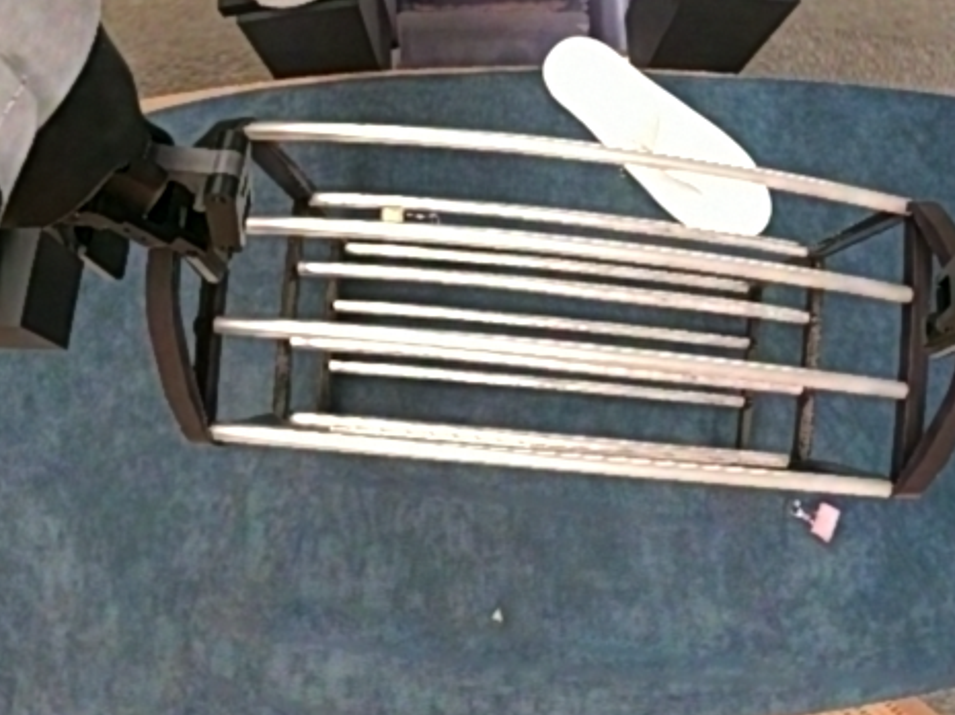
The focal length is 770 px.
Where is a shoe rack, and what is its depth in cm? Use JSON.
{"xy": [189, 381], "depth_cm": 34.5}
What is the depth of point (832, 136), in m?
0.783
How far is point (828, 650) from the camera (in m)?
0.840
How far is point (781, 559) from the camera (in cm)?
82.1
